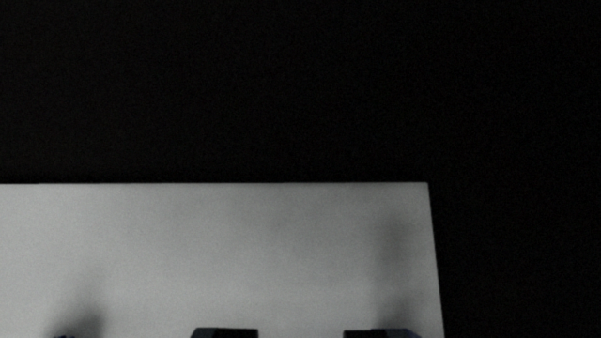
I wonder which is closer to the gripper fingertips, the surface at 188,10 or the surface at 552,326.
Options: the surface at 552,326 | the surface at 188,10
the surface at 552,326
From the jaws, how far left or right is the surface at 208,127?
Options: left by 4.2 cm | right by 4.2 cm
left by 4.2 cm
Using the camera on the wrist, should the hand be nudged up or down to point right at the surface at 208,127?
Options: up | down
up
Need depth of the surface at 208,127 from the camera.
Options: 10.2 cm | 6.9 cm | 22.2 cm | 15.1 cm
15.1 cm
